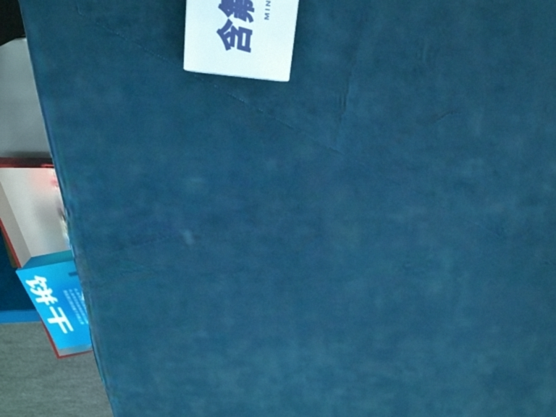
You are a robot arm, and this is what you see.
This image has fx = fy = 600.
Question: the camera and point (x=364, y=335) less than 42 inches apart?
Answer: Yes.

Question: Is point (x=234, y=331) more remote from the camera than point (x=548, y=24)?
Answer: Yes.

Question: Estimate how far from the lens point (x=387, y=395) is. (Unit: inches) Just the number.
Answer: 18

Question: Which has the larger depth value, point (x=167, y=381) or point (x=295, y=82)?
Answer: point (x=167, y=381)

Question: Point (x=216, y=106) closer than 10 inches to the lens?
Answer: No.

